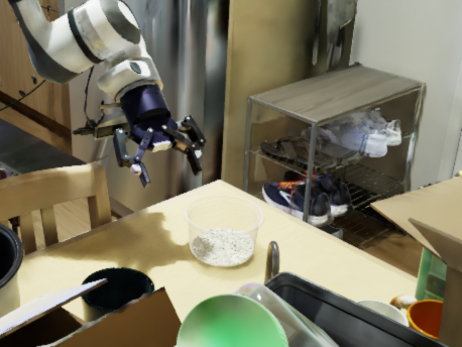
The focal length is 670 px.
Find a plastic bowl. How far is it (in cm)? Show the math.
Position in the image: (204, 246)
Edges: (188, 230), (257, 230)
Apparent size = 257 - 188 = 69 px
Actual size ≈ 11.8 cm
Distance = focal length * actual size / apparent size = 670 * 11.8 / 69 = 114.6 cm
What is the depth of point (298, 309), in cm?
50.6
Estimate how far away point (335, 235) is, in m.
2.475
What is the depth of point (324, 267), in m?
1.136
